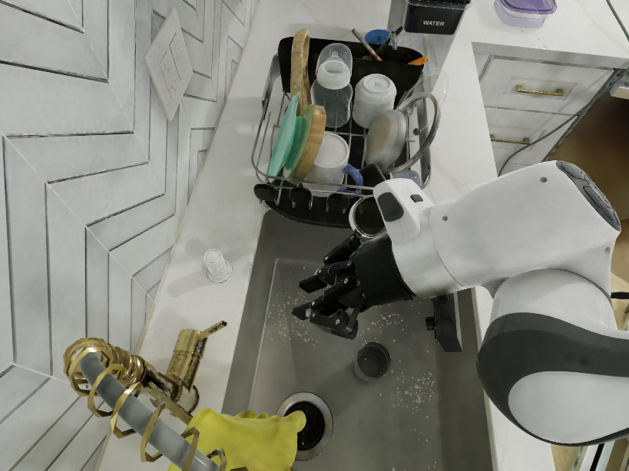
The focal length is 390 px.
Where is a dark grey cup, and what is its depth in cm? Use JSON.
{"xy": [369, 358], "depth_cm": 84.1}
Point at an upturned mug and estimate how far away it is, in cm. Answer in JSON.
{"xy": [369, 106], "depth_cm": 77.3}
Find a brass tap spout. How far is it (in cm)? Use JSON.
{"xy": [144, 376], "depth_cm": 39.2}
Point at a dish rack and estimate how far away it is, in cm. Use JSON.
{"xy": [336, 211], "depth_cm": 76.9}
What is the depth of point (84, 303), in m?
0.460
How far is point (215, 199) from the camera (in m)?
0.778
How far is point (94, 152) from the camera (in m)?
0.448
